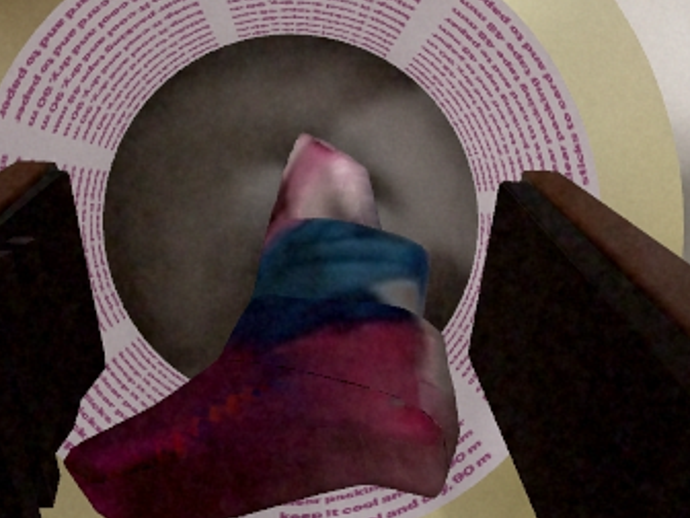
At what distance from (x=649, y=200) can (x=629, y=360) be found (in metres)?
0.044

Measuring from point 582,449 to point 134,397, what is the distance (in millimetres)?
78

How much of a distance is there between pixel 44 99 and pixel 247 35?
49 mm

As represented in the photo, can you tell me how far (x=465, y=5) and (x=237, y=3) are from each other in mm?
41

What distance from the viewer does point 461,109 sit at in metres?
0.112

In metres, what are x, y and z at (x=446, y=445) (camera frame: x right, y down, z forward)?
(0.013, 0.024, 0.075)

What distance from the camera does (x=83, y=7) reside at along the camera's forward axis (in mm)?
70

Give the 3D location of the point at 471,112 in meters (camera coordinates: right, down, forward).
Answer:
(0.024, -0.029, 0.108)

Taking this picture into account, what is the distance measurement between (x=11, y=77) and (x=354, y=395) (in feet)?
0.197

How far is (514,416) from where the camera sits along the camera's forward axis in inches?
2.37

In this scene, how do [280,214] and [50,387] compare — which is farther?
[280,214]

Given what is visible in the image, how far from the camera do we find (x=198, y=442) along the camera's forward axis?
6.9 centimetres

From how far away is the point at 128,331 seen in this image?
11.6 centimetres

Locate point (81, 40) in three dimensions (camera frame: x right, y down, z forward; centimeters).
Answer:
(-3.8, -3.1, 7.6)

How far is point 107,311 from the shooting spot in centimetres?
11.1

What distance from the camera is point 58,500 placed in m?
0.072

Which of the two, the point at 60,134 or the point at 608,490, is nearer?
the point at 608,490

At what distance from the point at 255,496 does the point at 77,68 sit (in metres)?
0.066

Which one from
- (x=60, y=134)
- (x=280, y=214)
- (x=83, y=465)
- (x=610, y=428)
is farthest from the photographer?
(x=280, y=214)

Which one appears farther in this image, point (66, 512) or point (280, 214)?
point (280, 214)

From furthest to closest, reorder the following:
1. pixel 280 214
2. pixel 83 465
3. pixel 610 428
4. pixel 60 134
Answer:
1. pixel 280 214
2. pixel 60 134
3. pixel 83 465
4. pixel 610 428

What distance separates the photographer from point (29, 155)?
0.265ft

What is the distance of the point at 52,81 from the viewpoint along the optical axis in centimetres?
7.7
